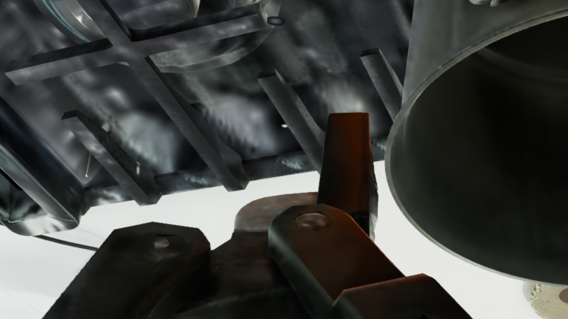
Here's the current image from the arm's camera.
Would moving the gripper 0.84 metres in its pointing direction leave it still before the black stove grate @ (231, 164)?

no

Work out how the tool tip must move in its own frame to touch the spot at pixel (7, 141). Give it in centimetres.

left: 23.1, down: 15.6, forward: 34.1

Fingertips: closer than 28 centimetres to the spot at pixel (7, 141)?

no

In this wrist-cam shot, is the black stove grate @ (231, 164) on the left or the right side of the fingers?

left

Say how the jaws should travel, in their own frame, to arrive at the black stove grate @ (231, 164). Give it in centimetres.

left: 10.0, down: 17.1, forward: 34.7

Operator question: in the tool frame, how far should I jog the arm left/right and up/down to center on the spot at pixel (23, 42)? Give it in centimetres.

left: 22.2, down: 10.1

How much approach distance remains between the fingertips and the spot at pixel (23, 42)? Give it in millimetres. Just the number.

361

